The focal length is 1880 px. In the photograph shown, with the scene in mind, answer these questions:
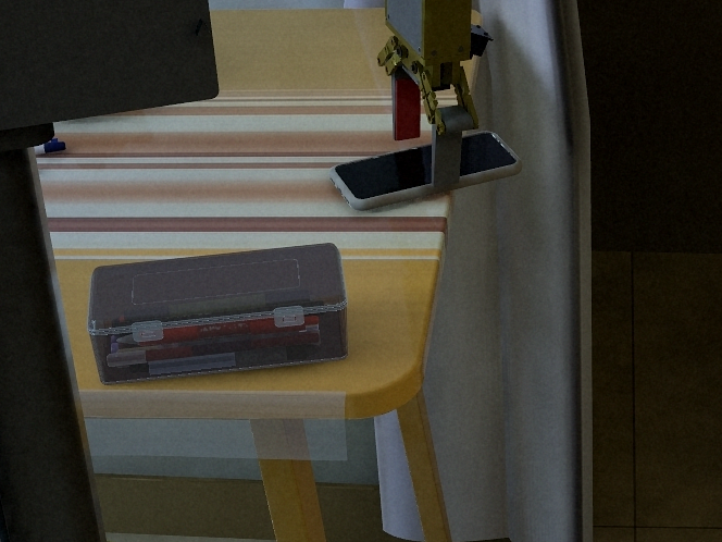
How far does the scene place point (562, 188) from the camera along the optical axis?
1.86 m

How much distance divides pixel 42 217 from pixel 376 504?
1448mm

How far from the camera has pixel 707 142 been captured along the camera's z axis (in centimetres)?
277.7

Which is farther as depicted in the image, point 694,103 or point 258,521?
point 694,103

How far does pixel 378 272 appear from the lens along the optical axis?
1467 millimetres

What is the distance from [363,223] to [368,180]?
0.06m

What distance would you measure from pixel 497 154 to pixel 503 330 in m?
0.56

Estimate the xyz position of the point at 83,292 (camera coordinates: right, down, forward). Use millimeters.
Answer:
(-216, 17, 1473)

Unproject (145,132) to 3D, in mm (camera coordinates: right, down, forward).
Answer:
(-194, -125, 1700)

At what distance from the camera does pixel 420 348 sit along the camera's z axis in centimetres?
137.3

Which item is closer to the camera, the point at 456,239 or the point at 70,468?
the point at 70,468

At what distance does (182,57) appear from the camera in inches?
31.73

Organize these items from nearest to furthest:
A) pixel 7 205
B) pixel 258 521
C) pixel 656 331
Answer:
1. pixel 7 205
2. pixel 258 521
3. pixel 656 331

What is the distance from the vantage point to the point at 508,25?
187.1 centimetres

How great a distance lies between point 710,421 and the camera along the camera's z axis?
2.51 m

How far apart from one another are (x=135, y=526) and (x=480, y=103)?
765mm

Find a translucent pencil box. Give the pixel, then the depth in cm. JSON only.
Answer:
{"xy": [184, 340], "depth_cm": 134.2}

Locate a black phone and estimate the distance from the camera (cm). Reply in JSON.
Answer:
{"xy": [375, 188], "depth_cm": 156.0}

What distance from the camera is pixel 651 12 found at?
105.64 inches
